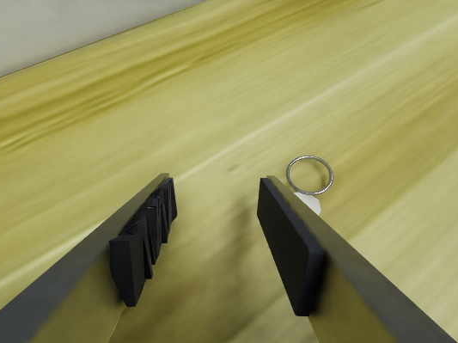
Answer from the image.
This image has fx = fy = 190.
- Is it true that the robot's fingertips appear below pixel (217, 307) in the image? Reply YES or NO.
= NO
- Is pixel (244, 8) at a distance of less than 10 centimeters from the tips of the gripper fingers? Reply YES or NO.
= NO
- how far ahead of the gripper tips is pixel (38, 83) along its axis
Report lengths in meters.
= 0.092
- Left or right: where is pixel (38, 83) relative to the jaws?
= left
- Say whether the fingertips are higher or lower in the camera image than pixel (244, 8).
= lower
